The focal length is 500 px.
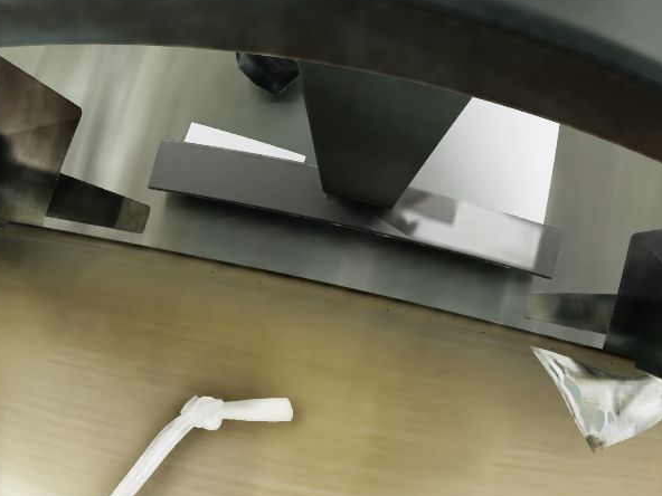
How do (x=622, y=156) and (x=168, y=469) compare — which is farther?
(x=622, y=156)

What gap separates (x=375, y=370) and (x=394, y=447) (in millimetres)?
25

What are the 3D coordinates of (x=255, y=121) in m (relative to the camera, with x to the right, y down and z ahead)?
(-0.117, -0.199, 0.764)

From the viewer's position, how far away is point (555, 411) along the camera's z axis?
14.2 centimetres

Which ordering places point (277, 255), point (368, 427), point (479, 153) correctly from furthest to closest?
point (277, 255)
point (479, 153)
point (368, 427)

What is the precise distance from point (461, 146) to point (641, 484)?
2.012ft

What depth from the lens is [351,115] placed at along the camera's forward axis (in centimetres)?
34.7

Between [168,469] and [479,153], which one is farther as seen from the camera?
[479,153]

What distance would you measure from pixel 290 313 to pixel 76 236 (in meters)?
0.07

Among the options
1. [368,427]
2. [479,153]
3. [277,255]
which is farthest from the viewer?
[277,255]

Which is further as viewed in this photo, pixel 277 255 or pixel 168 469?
pixel 277 255

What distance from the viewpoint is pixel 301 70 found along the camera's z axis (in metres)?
0.29

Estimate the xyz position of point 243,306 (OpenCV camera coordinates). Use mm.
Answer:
(-26, 17, 146)

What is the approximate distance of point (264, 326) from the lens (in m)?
0.14

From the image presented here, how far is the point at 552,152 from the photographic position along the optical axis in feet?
2.30

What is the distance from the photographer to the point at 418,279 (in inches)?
29.24

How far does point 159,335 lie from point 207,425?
3.1cm

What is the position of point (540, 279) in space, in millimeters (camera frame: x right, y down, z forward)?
(326, 42, 740)

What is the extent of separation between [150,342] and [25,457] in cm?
6.7

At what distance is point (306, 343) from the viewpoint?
5.70 inches

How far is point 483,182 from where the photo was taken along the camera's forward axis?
27.52 inches

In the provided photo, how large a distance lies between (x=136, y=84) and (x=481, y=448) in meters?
0.81

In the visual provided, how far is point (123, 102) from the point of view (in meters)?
0.77
